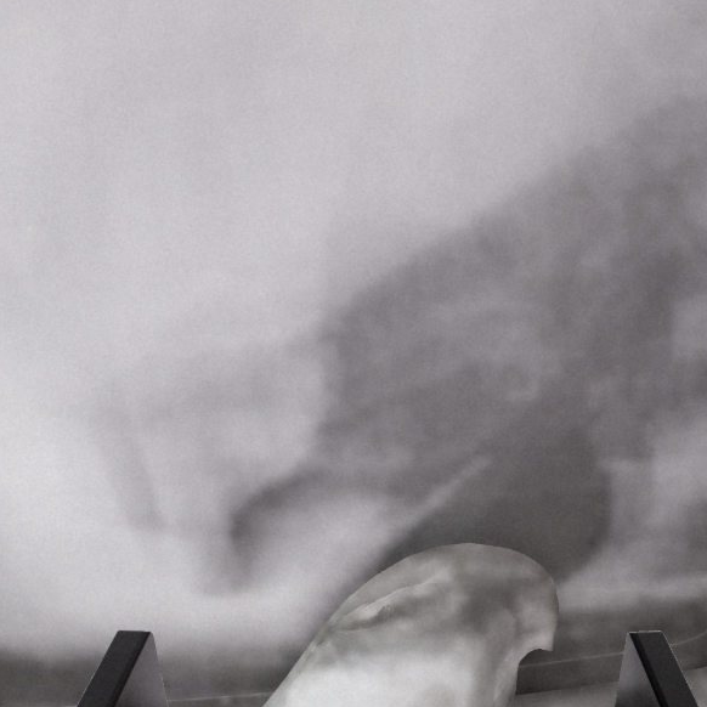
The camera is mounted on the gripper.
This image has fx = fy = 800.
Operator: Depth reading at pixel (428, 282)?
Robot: Maybe 133 mm.
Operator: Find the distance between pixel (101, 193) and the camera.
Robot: About 127 mm from the camera.
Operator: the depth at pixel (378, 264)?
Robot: Close to 132 mm.
